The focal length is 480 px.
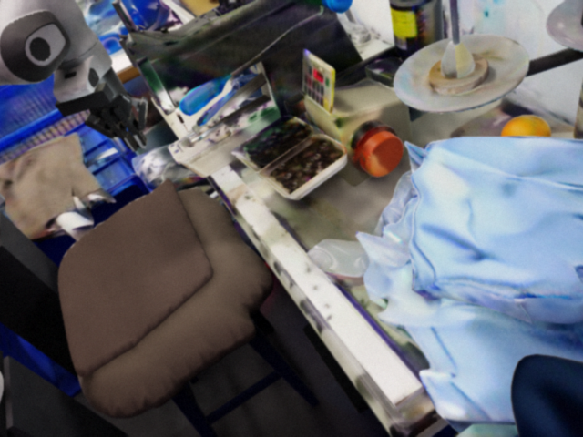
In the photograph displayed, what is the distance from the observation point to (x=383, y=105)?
756 mm

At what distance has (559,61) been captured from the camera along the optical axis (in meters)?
0.50

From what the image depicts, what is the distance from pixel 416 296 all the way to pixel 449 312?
56mm

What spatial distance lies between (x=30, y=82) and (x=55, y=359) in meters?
0.85

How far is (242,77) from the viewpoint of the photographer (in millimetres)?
1100

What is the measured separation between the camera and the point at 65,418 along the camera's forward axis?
0.85 metres

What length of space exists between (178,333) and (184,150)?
0.33 m

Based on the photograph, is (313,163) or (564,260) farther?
(313,163)

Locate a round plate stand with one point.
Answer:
(465,86)

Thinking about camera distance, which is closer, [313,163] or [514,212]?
[514,212]

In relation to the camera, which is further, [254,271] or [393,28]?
[254,271]

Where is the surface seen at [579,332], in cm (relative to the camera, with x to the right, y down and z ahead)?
(31.0, 12.3, 52.1)

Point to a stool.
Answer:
(196, 419)

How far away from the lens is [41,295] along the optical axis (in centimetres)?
113.6

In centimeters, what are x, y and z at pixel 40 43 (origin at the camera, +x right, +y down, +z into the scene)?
(-36.3, -25.4, 67.9)

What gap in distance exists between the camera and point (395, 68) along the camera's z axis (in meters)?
0.79

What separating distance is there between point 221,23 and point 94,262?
0.62 meters

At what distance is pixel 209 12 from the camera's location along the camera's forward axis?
757 millimetres

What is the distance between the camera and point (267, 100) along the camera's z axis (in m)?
0.86
